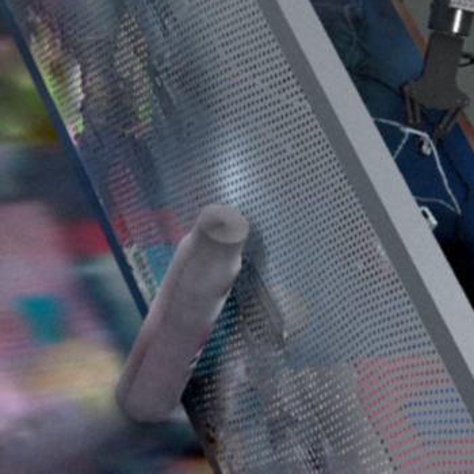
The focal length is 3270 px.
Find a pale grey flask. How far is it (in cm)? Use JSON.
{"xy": [195, 281], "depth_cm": 377.7}
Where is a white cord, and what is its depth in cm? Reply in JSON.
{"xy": [404, 129], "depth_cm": 418.2}
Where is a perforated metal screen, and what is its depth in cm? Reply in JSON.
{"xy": [255, 298], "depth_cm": 382.2}
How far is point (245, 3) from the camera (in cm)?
375.5
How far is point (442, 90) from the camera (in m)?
4.220
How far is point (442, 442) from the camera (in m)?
3.493
